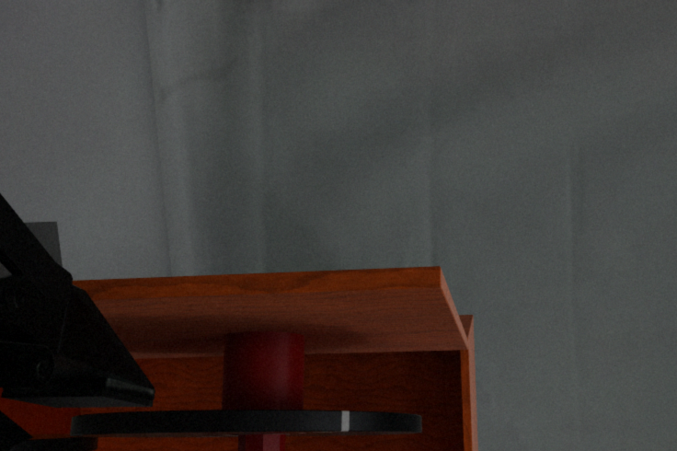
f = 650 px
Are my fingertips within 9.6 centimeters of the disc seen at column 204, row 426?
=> Yep
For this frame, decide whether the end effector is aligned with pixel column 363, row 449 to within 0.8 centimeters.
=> Nope
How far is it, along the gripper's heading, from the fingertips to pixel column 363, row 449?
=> Roughly 34.2 centimeters ahead of the tips.
